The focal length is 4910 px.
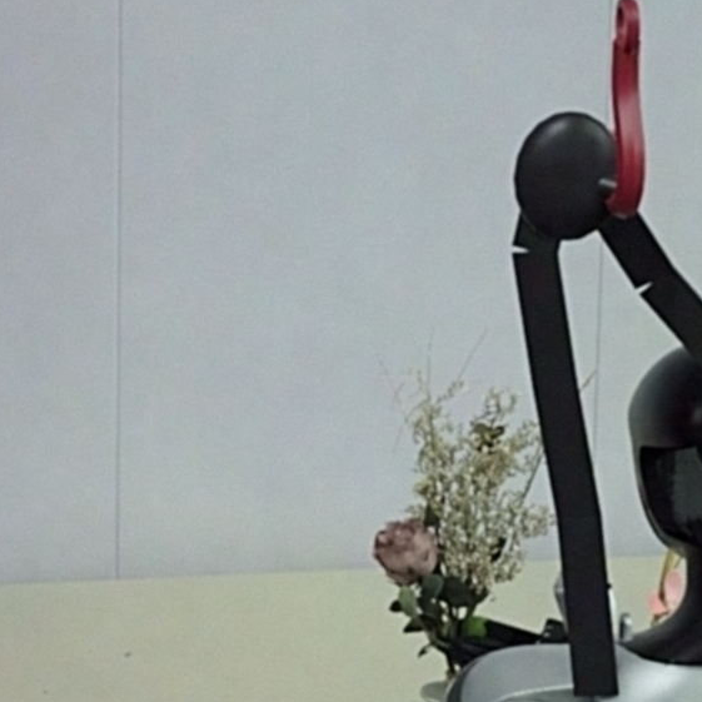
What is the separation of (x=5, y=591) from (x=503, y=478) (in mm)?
740

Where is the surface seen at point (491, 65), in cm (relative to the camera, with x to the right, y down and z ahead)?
(11.5, -23.4, 403.1)

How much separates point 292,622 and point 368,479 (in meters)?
0.164

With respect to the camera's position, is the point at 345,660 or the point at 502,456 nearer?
the point at 502,456

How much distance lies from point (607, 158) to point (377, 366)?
43.33 inches

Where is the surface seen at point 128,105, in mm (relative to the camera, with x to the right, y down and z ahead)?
(-181, -199, 3991)

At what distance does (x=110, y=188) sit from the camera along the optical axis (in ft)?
13.159

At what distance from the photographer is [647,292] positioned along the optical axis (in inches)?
120.60

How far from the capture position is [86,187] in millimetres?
4007

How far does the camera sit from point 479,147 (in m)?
4.053

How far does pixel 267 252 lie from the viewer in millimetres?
4051

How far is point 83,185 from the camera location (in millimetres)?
4006

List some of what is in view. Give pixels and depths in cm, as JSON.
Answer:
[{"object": "flower bouquet", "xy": [403, 566], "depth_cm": 346.2}]

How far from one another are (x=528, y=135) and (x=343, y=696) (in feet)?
3.176

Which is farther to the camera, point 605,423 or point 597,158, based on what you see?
point 605,423

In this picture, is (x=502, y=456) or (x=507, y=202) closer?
(x=502, y=456)

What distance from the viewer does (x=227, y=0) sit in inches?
156.54

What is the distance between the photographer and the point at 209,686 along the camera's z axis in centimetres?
390.2
